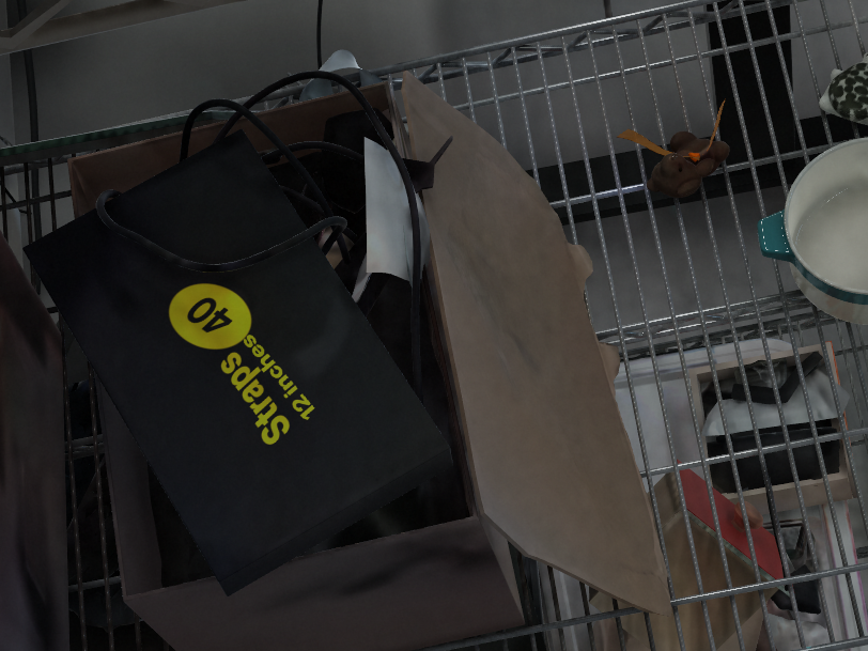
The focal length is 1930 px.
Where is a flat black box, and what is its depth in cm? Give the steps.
Pixel: (283, 377)
Edges: (125, 422), (348, 291)
Span in pixels = sqrt((348 - 125)^2 + (422 - 291)^2) = 259 px
Real span: about 15.5 cm
Distance from the camera = focal length * real span / span in pixels = 1930 * 15.5 / 259 = 115.5 cm
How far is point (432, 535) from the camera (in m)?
1.159
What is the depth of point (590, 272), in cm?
143.5
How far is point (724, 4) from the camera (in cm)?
188.1
